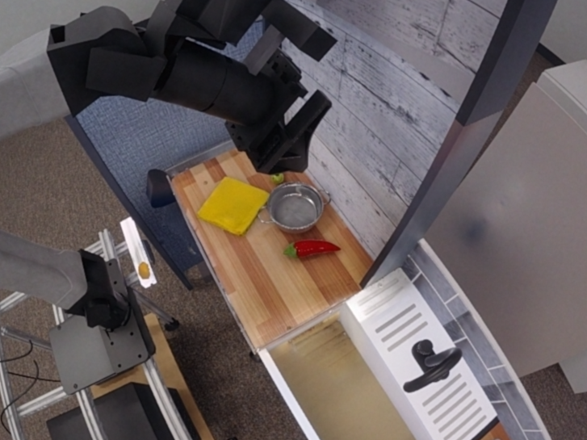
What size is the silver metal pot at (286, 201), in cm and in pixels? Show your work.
True span ≈ 9.8 cm
Edges: (278, 228), (308, 184)
Span in pixels = sqrt((308 - 278)^2 + (228 - 184)^2) = 53 px
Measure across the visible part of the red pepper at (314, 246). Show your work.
True span ≈ 8.5 cm
Edges: (283, 252), (332, 243)
Span in pixels = sqrt((332 - 283)^2 + (252 - 243)^2) = 50 px
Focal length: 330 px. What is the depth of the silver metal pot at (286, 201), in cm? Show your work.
Depth = focal length * true span / span in pixels = 330 * 9.8 / 53 = 61.0 cm
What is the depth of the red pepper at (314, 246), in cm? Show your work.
Depth = focal length * true span / span in pixels = 330 * 8.5 / 50 = 56.1 cm
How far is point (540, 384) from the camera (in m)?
0.872
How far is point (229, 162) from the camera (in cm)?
65.9
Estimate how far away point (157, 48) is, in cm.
19.7
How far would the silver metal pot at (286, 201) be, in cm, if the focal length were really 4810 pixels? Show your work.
Depth = focal length * true span / span in pixels = 4810 * 9.8 / 53 = 889.4 cm
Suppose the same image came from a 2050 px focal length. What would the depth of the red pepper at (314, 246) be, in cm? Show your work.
Depth = focal length * true span / span in pixels = 2050 * 8.5 / 50 = 348.5 cm
